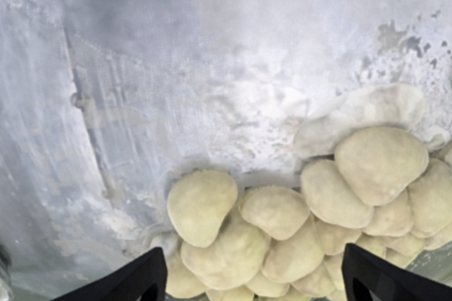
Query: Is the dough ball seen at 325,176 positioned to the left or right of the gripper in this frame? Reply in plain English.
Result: The answer is right.
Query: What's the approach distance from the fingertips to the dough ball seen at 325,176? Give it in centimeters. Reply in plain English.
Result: Close to 11.3 cm.
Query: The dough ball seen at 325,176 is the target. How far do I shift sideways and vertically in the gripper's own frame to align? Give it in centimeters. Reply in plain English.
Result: Shift 5.7 cm to the right and 1.6 cm down.
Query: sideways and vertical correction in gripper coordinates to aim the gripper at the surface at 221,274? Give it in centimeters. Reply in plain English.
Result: The in-plane displacement from the gripper axis to the surface at 221,274 amounts to 2.8 cm to the left and 10.1 cm down.
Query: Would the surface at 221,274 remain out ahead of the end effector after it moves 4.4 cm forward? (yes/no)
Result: yes
